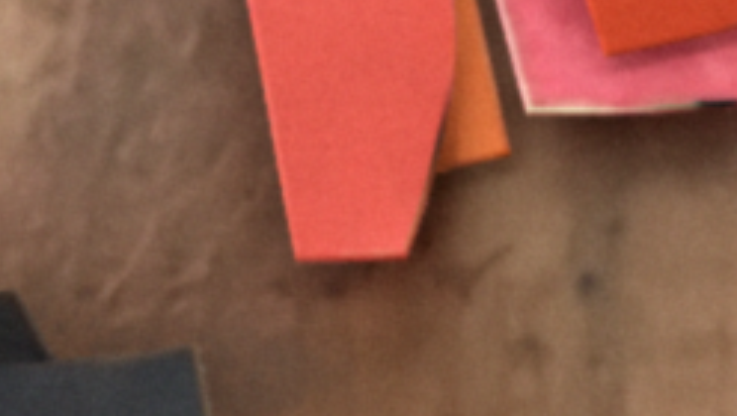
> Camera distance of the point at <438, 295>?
0.484m from the camera.
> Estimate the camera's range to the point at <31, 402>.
Around 0.438m.
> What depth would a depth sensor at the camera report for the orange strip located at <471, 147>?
I'd estimate 0.494m.
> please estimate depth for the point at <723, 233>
It's 0.488m away.
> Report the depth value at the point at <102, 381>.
The camera is 0.437m from the point at <102, 381>.
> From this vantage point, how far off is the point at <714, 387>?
0.475m or so.
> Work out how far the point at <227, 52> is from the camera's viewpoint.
About 0.506m.
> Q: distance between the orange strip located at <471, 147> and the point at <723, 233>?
It's about 0.046m.
